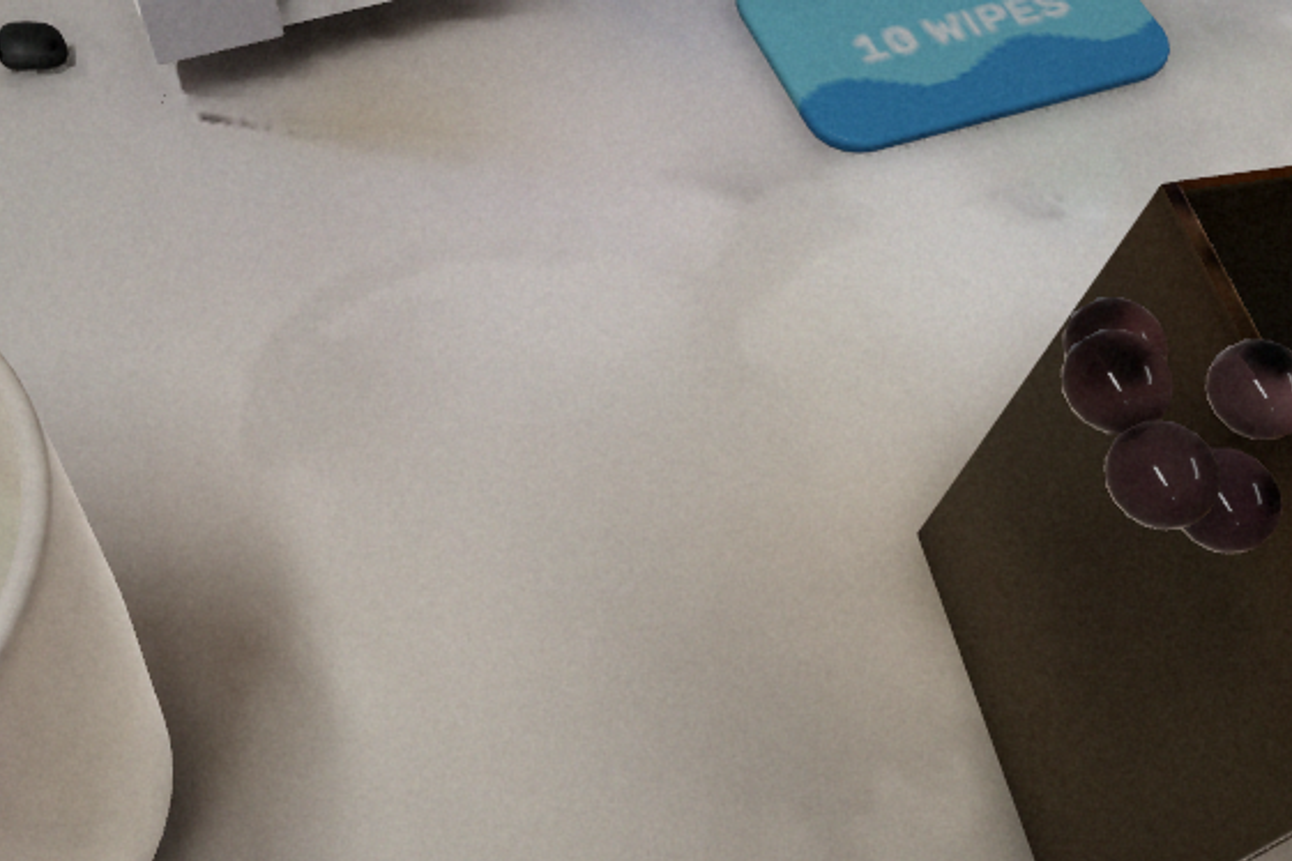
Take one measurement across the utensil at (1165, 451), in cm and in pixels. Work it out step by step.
True size ≈ 3.3 cm
Edges: (1068, 320), (1240, 552)
Size in pixels = √((1240 − 1068)² + (552 − 320)²) = 289 px
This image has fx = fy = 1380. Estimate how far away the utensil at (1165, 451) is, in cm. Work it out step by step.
Distance = focal length × true size ÷ size in pixels = 1380 × 3.3 ÷ 289 = 15.8 cm
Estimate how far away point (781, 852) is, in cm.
23.2
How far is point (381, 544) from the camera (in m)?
0.256
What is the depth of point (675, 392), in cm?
27.7
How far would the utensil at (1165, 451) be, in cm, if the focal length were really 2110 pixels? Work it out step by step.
Distance = focal length × true size ÷ size in pixels = 2110 × 3.3 ÷ 289 = 24.1 cm
